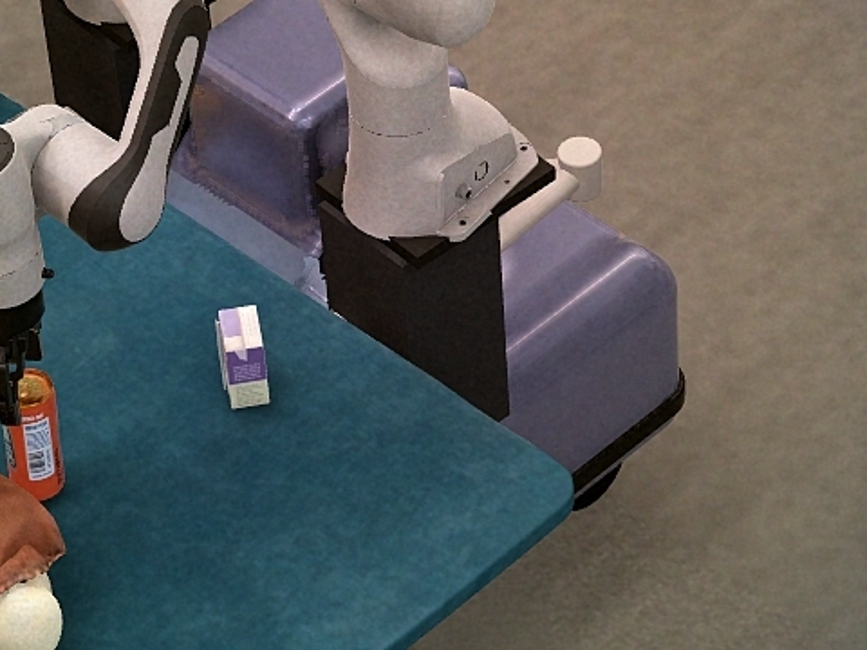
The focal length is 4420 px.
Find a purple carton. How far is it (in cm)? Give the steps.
Pixel: (235, 334)
Edge pixels: (235, 309), (249, 406)
Apparent span = √((249 - 235)² + (406 - 309)²) = 98 px
True span ≈ 10.4 cm
Depth = focal length × true span / apparent span = 4420 × 10.4 / 98 = 469.1 cm
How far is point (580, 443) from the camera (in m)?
5.277
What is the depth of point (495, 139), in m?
4.798
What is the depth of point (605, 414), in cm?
528.7
